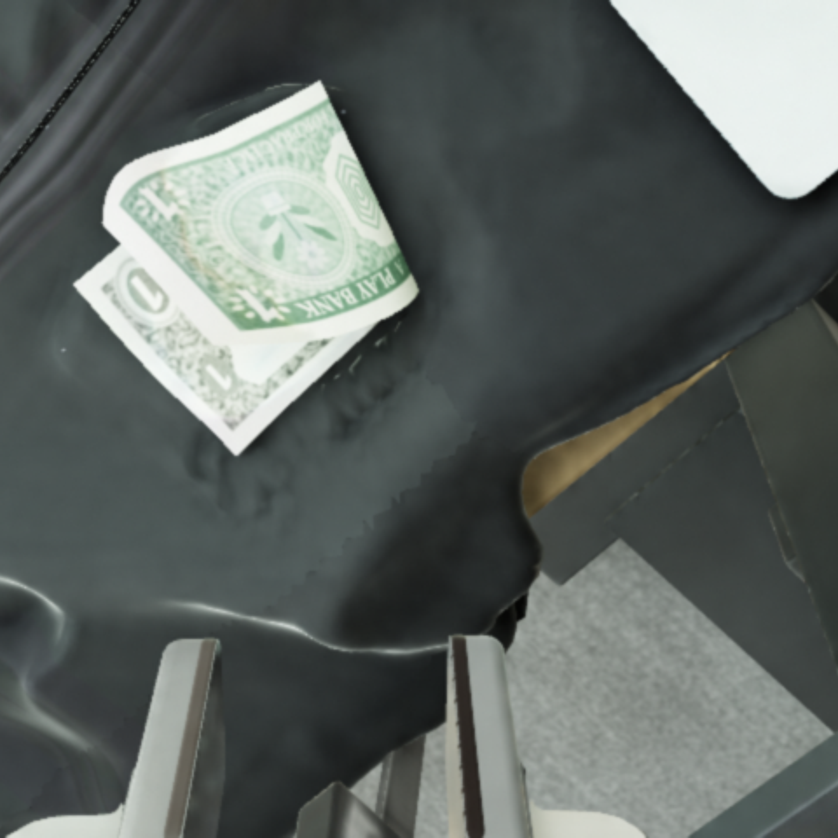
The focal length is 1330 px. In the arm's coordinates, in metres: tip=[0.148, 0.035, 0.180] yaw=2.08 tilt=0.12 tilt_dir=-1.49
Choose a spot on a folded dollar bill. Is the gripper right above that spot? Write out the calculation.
Folded dollar bill: pixel (189, 276)
Where the gripper would land: (444, 221)
Error right in the picture ≈ -0.064 m
Error up in the picture ≈ -0.009 m
Picture right, in the arm's axes = (cos(yaw), sin(yaw)) = (cos(2.08), sin(2.08)) = (-0.487, 0.873)
Picture up, in the arm's axes = (-sin(yaw), cos(yaw)) = (-0.873, -0.487)
Move = error right × picture right + error up × picture up = -0.064 × (-0.487, 0.873) + (-0.009) × (-0.873, -0.487) = (0.039, -0.051) m
Target = tip + move = (0.148, 0.035) + (0.039, -0.051) = (0.187, -0.016) m
Length of the move = √(0.039² + (-0.051)²) = 0.064 m
Lined up (within 0.02 m)? 0.064 ≥ 0.02, so no
